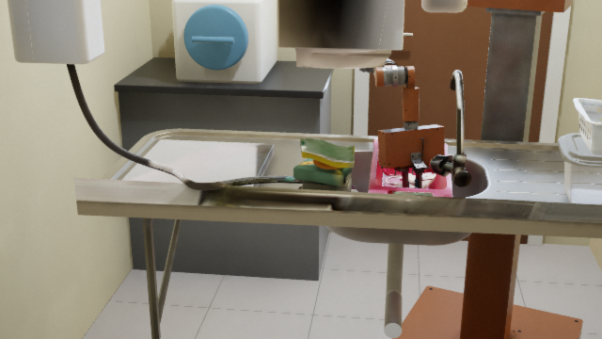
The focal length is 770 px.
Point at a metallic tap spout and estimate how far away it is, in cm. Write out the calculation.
Location: (457, 82)
Edge pixels: (455, 69), (460, 155)
Size in the image = √((460 − 455)² + (155 − 69)²) = 86 px
Physical size ≈ 20.0 cm
Depth = focal length × physical size / size in the image = 770 × 20.0 / 86 = 179.1 cm
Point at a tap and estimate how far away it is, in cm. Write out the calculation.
Location: (462, 178)
Edge pixels: (453, 155), (460, 187)
Size in the image = √((460 − 453)² + (187 − 155)²) = 33 px
Physical size ≈ 7.3 cm
Depth = focal length × physical size / size in the image = 770 × 7.3 / 33 = 170.3 cm
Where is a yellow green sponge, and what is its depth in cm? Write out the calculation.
Location: (337, 156)
Edge pixels: (301, 147), (354, 158)
Size in the image = √((354 − 301)² + (158 − 147)²) = 54 px
Physical size ≈ 12.1 cm
Depth = focal length × physical size / size in the image = 770 × 12.1 / 54 = 172.5 cm
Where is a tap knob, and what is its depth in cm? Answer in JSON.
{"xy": [438, 167], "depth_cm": 170.6}
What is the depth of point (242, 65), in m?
3.168
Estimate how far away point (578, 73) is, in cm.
347.7
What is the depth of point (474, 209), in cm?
167.1
